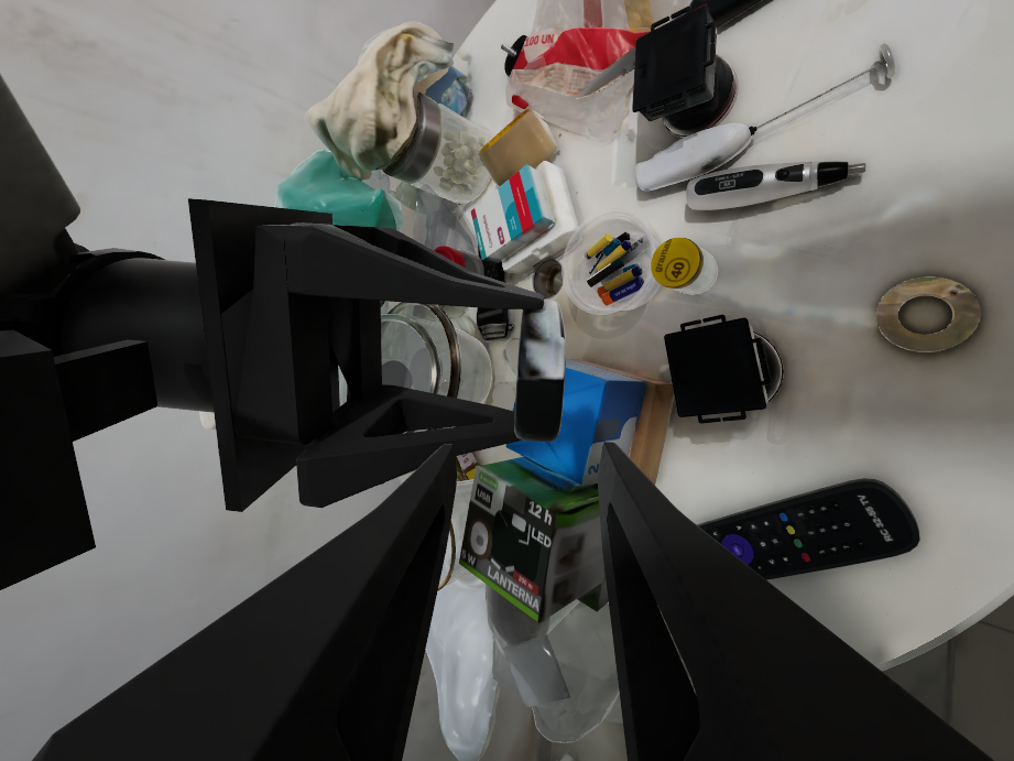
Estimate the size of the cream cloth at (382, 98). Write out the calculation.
True size ≈ 21.2 cm
Endpoints: (333, 156), (438, 33)
Apparent size = √((438 − 333)² + (156 − 33)²) = 162 px
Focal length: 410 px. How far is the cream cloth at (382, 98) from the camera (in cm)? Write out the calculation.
Distance = focal length × true size / apparent size = 410 × 21.2 / 162 = 53.7 cm
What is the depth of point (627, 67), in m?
0.42
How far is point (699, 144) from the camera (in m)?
0.36
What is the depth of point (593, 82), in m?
0.44
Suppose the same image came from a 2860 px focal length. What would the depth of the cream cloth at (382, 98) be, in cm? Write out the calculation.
Distance = focal length × true size / apparent size = 2860 × 21.2 / 162 = 374.3 cm
